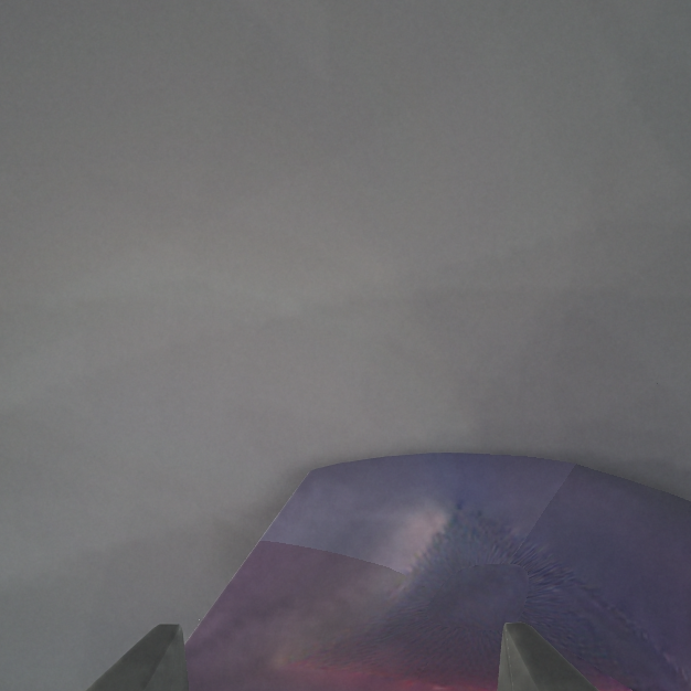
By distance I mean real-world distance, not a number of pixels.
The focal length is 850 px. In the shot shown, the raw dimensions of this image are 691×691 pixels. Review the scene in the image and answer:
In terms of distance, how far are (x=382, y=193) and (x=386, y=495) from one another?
65 millimetres

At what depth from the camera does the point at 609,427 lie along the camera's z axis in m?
0.10

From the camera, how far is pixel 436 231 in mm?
67

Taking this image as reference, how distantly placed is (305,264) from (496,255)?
1.6cm

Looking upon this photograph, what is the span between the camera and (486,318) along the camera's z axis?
81mm

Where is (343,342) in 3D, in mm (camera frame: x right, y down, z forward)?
(0, 0, 88)

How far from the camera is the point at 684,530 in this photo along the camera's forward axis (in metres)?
0.12

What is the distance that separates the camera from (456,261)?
71 mm

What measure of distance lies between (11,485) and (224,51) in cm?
7.1

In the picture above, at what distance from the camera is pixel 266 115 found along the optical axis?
0.181ft

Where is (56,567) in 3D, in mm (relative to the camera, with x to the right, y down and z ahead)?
(-42, 32, 124)

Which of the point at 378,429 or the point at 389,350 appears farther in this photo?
the point at 378,429

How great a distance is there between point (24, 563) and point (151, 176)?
0.08 m

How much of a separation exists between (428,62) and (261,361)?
0.05 metres

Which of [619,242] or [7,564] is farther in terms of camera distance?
[7,564]

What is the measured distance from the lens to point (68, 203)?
0.06 metres

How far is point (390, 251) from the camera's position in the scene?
0.231 ft

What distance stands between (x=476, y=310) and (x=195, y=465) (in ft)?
0.16

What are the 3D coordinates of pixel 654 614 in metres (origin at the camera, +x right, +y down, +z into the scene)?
(0.045, 0.040, 0.123)

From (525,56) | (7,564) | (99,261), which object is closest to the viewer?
(525,56)

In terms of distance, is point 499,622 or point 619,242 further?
point 499,622

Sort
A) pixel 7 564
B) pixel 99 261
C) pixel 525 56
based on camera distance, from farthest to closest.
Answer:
1. pixel 7 564
2. pixel 99 261
3. pixel 525 56

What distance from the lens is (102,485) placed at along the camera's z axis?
0.11 meters
